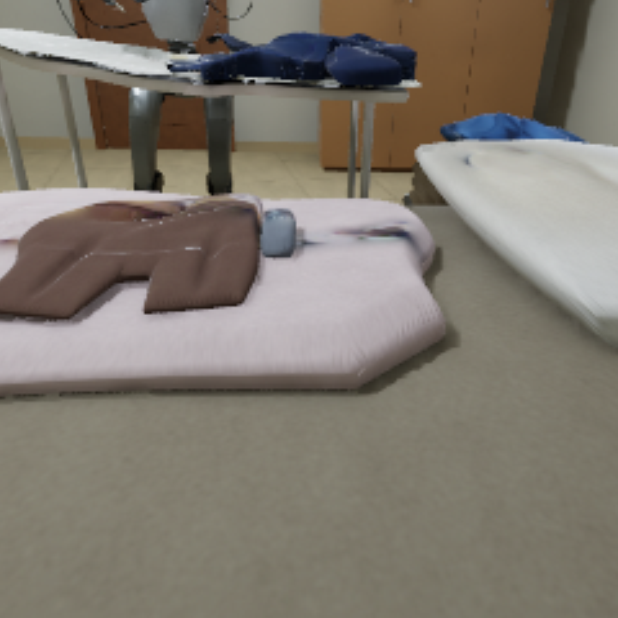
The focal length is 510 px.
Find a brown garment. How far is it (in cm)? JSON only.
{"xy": [191, 248], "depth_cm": 71.0}
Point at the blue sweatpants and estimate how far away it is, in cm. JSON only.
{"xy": [258, 60], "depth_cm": 109.6}
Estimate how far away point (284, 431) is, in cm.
48.4
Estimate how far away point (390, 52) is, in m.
1.150
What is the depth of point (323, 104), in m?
3.000
